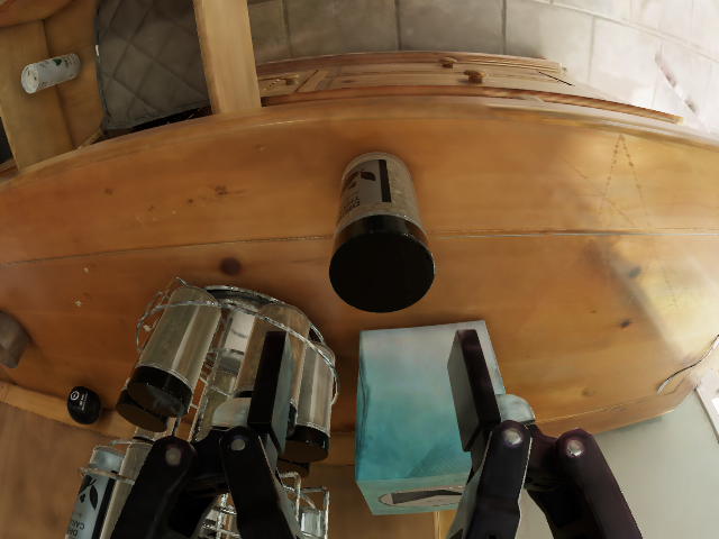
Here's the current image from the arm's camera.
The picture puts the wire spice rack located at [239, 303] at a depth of 10.4 inches.
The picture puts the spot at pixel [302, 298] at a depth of 11.0 inches.
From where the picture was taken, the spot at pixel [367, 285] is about 5.9 inches away.
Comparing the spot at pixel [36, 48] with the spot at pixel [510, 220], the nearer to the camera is the spot at pixel [510, 220].
